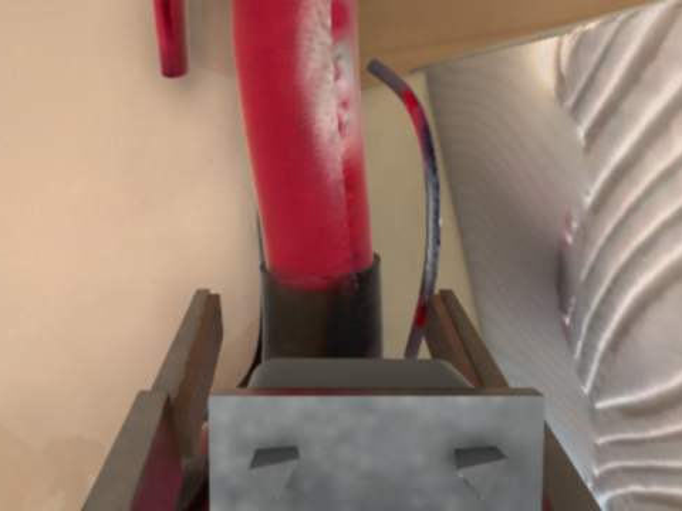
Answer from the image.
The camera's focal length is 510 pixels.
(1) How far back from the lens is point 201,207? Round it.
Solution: Depth: 19 centimeters.
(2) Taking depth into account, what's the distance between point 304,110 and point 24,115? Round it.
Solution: Looks like 13 centimeters.
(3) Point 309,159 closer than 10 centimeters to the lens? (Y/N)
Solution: N.
